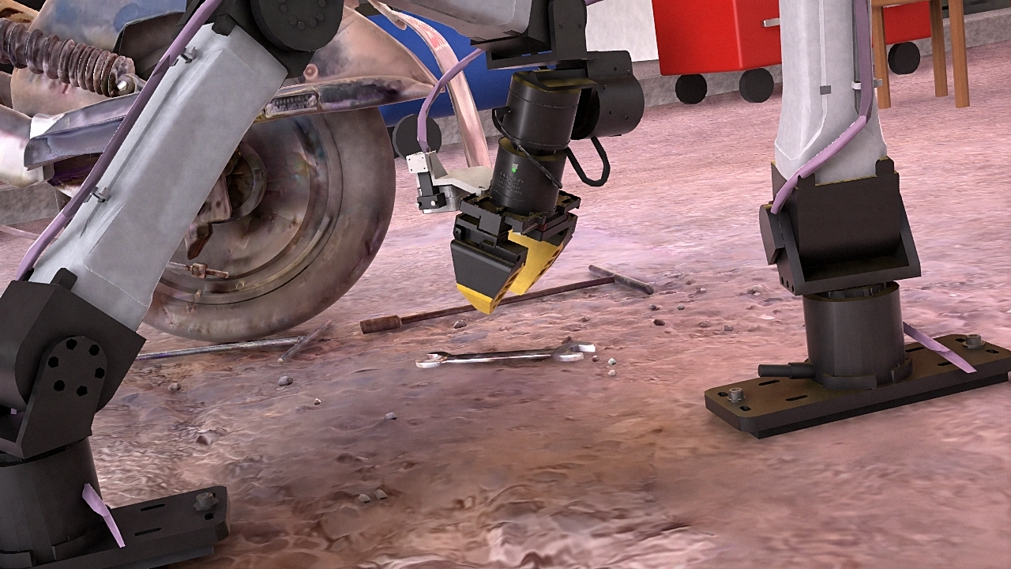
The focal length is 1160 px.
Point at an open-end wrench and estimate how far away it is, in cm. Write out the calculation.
Position in the image: (569, 351)
Endpoints: (416, 363), (595, 350)
Size in the image = √((595 - 416)² + (363 - 350)²) = 179 px
Actual size ≈ 16.1 cm
Distance = focal length · actual size / size in the image = 1160 · 16.1 / 179 = 104.3 cm
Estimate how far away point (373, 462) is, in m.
0.801
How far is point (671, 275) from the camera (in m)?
1.237
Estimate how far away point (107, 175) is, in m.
0.693
